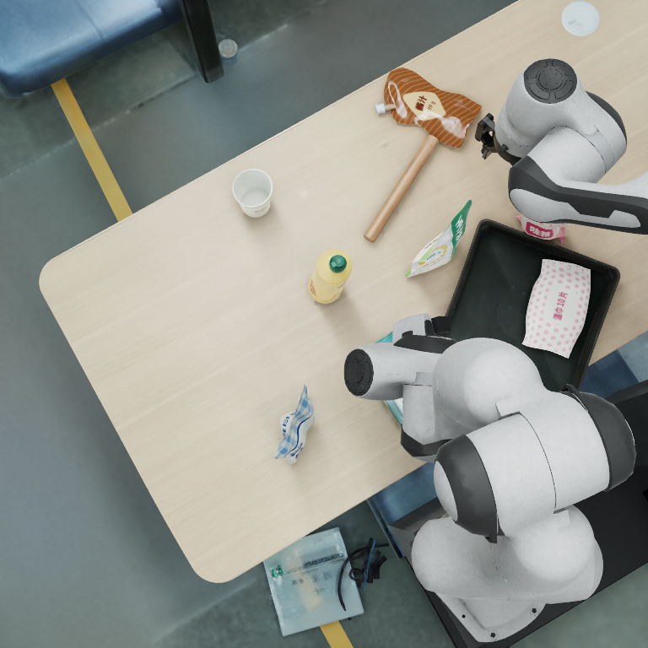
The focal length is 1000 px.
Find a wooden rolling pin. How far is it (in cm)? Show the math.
Position in the image: (423, 154)
Endpoints: (367, 240), (434, 136)
Size in pixels = √((434 − 367)² + (240 − 136)²) = 124 px
Physical size ≈ 24.5 cm
Distance = focal length × physical size ÷ size in pixels = 1000 × 24.5 ÷ 124 = 197.6 cm
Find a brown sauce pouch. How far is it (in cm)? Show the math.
Position in the image: (430, 107)
Endpoints: (384, 86), (468, 126)
Size in pixels = √((468 − 384)² + (126 − 86)²) = 93 px
Physical size ≈ 18.5 cm
Distance = focal length × physical size ÷ size in pixels = 1000 × 18.5 ÷ 93 = 198.9 cm
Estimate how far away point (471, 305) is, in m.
1.899
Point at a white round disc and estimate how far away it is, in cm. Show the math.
Position in the image: (579, 13)
Endpoints: (561, 18), (599, 18)
Size in pixels = 599 − 561 = 38 px
Physical size ≈ 7.7 cm
Distance = focal length × physical size ÷ size in pixels = 1000 × 7.7 ÷ 38 = 202.6 cm
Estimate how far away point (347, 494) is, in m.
1.842
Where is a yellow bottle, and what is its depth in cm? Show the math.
Position in the image: (332, 286)
Endpoints: (314, 269), (344, 283)
Size in pixels = √((344 − 314)² + (283 − 269)²) = 33 px
Physical size ≈ 5.9 cm
Distance = focal length × physical size ÷ size in pixels = 1000 × 5.9 ÷ 33 = 178.8 cm
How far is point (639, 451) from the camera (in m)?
2.025
